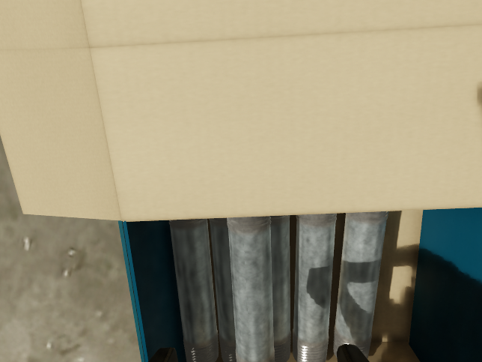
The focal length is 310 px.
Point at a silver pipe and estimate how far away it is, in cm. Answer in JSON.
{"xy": [204, 356], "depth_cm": 16.9}
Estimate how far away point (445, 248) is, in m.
0.14
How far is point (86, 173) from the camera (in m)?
0.10
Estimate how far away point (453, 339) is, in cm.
14.1
